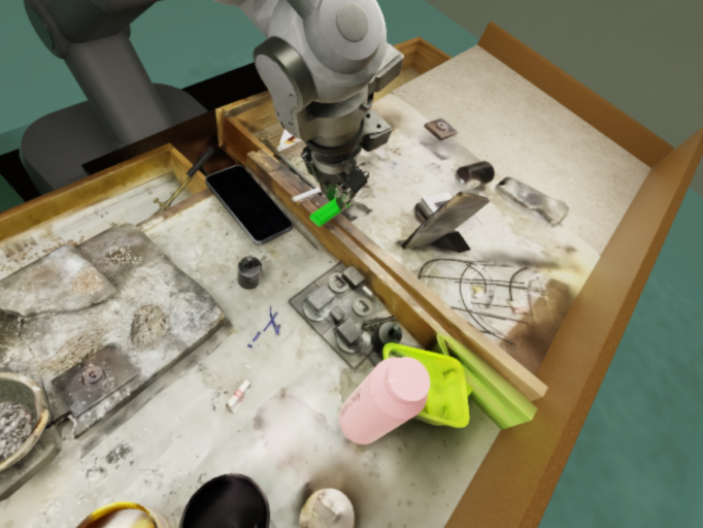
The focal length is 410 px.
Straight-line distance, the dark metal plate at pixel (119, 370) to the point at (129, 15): 85.7 cm.
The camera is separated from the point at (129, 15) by 92.7 cm.
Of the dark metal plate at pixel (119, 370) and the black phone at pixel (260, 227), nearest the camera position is the dark metal plate.
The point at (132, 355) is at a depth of 50.0 cm.
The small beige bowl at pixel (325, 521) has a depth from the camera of 47.4 cm.
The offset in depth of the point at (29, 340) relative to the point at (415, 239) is -20.4 cm.
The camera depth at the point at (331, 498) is 48.3 cm.
